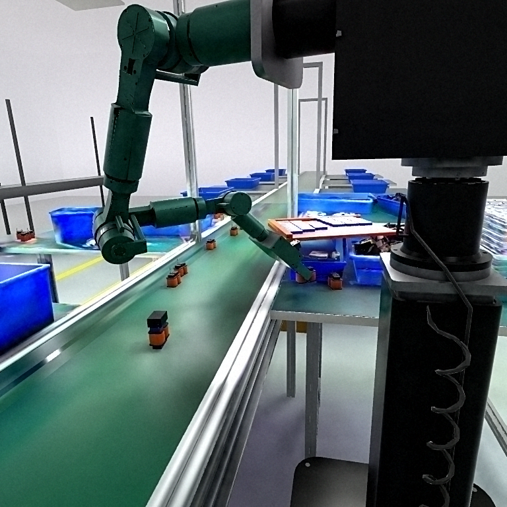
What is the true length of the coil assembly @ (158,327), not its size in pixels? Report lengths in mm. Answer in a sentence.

The longest side of the coil assembly @ (158,327) is approximately 80 mm.

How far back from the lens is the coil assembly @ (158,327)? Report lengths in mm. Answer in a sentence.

The photo places the coil assembly @ (158,327) at a depth of 746 mm.

